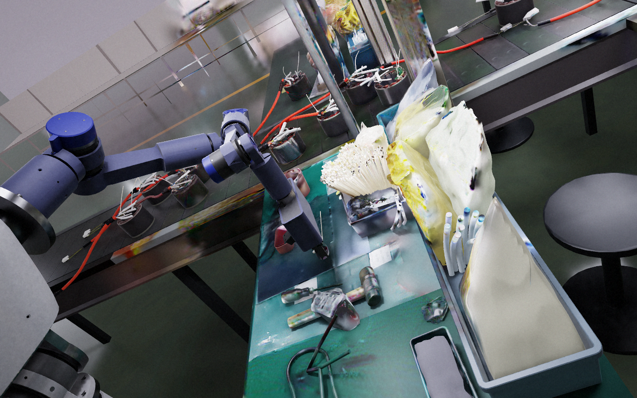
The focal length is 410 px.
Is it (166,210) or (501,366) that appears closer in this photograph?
(501,366)

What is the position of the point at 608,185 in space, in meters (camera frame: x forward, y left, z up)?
(1.147, -0.817, 0.038)

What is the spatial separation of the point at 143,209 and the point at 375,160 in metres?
1.08

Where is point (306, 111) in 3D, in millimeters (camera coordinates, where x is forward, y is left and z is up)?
(1740, 50, 375)

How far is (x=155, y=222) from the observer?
164.1cm

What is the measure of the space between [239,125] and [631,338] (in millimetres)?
1329

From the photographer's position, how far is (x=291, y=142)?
141.8cm

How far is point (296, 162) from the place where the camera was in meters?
1.44

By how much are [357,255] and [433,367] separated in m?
0.35

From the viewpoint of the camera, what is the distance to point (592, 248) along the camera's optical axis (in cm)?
103.7

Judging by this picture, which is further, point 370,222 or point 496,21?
point 496,21

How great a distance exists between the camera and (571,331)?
52.3cm

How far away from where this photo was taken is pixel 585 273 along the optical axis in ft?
4.82

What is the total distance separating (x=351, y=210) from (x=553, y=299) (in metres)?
0.51

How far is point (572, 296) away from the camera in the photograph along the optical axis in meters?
1.43

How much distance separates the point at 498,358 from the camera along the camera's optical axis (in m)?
0.55

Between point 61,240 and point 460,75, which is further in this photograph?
point 61,240
